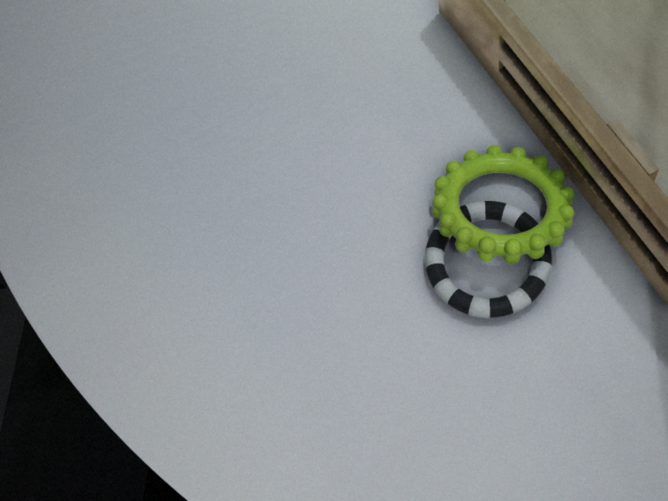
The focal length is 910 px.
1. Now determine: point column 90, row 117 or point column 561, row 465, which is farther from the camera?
Point column 90, row 117
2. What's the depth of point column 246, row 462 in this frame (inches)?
16.6 inches
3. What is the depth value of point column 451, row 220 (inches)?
16.9 inches
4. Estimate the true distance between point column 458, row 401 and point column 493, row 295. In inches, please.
2.1 inches
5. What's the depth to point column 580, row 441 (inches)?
15.9 inches
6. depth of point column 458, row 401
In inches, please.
16.5 inches
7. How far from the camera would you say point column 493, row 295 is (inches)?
17.2 inches
